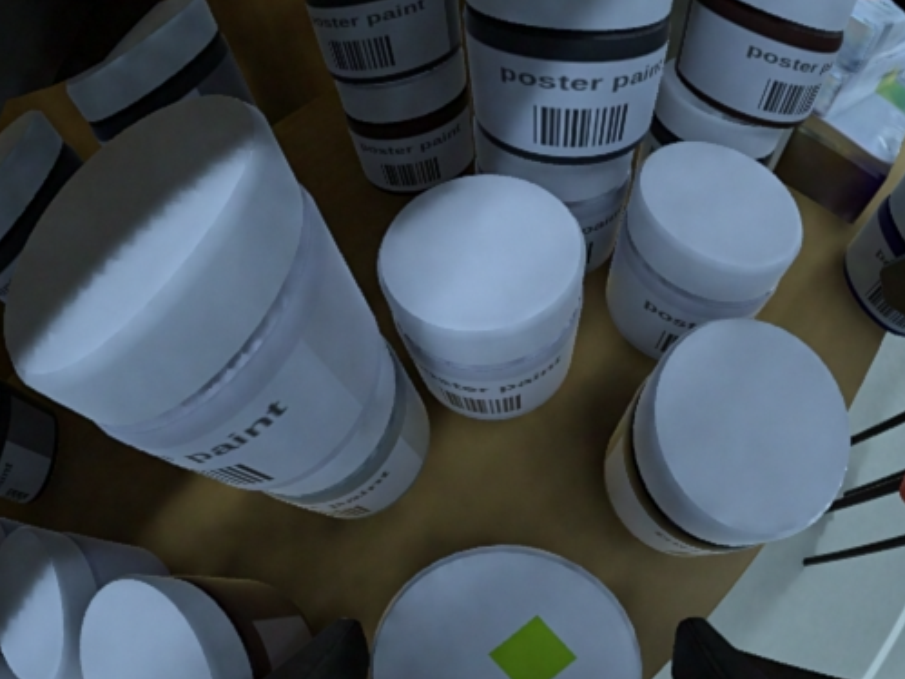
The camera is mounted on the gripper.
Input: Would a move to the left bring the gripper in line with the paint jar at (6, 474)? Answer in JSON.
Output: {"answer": true}
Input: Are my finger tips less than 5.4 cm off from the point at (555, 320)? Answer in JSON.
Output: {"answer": false}
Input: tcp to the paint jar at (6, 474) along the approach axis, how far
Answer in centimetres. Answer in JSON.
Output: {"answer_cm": 1.7}
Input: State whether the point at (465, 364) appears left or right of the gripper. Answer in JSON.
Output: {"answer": "left"}
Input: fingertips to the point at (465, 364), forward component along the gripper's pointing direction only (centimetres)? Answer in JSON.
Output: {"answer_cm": 3.3}
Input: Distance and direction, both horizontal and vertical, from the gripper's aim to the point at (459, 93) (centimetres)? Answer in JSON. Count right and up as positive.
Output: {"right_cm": -2.3, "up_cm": 12.6}
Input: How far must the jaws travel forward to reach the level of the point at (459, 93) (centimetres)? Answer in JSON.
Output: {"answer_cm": 10.9}
